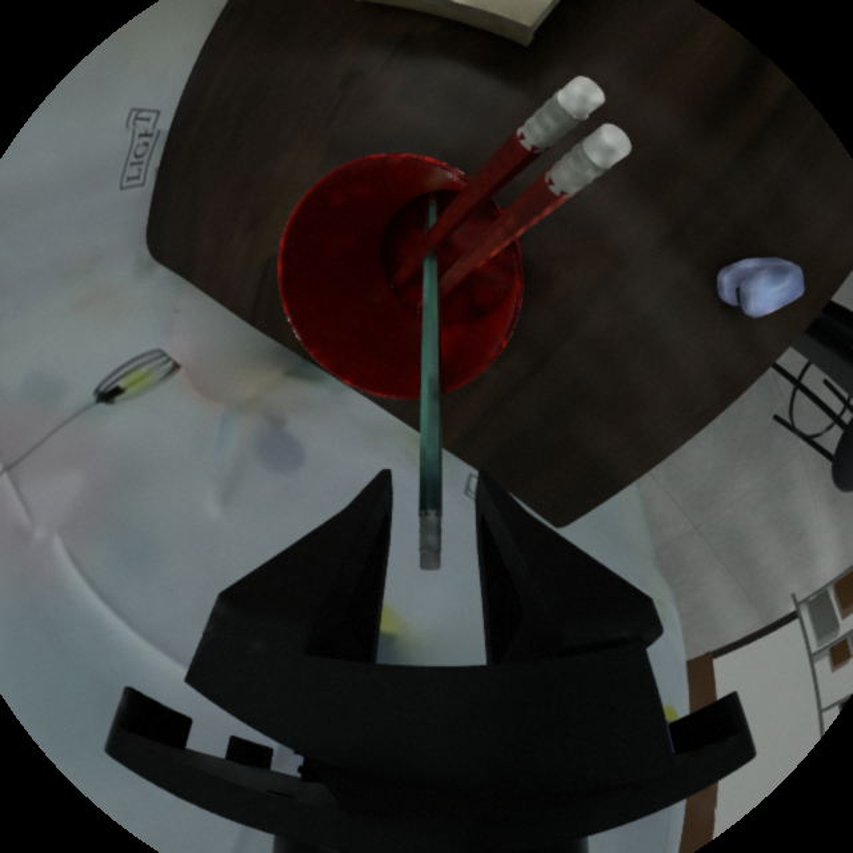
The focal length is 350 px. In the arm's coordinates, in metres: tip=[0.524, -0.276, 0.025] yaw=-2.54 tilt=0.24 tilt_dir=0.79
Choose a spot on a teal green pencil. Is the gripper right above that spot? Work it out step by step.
Teal green pencil: at (432, 321)
Going straight down, the gripper lands at: (438, 472)
Offset right in the image ≈ -0.015 m
Offset up in the image ≈ 0.040 m
Image right, in the arm's axes = (cos(yaw), sin(yaw)) = (cos(-2.54), sin(-2.54)) = (-0.824, -0.566)
Image up, in the arm's axes = (-sin(yaw), cos(yaw)) = (0.566, -0.824)
Move = offset right × image right + offset up × image up = -0.015 × (-0.824, -0.566) + 0.040 × (0.566, -0.824) = (0.035, -0.024) m
New position = tip + move = (0.524, -0.276) + (0.035, -0.024) = (0.559, -0.300) m
Distance to move = √(0.035² + (-0.024)²) = 0.042 m
Lined up (within 0.02 m)? 0.042 ≥ 0.02, so no
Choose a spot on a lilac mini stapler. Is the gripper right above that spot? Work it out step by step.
Lilac mini stapler: at (764, 279)
Going straight down, the gripper lands at: (438, 472)
Offset right in the image ≈ 0.175 m
Offset up in the image ≈ 0.089 m
Image right, in the arm's axes = (cos(yaw), sin(yaw)) = (cos(-2.54), sin(-2.54)) = (-0.824, -0.566)
Image up, in the arm's axes = (-sin(yaw), cos(yaw)) = (0.566, -0.824)
Move = offset right × image right + offset up × image up = 0.175 × (-0.824, -0.566) + 0.089 × (0.566, -0.824) = (-0.094, -0.172) m
New position = tip + move = (0.524, -0.276) + (-0.094, -0.172) = (0.430, -0.448) m
Distance to move = √((-0.094)² + (-0.172)²) = 0.196 m
Lined up (within 0.02 m)? 0.196 ≥ 0.02, so no
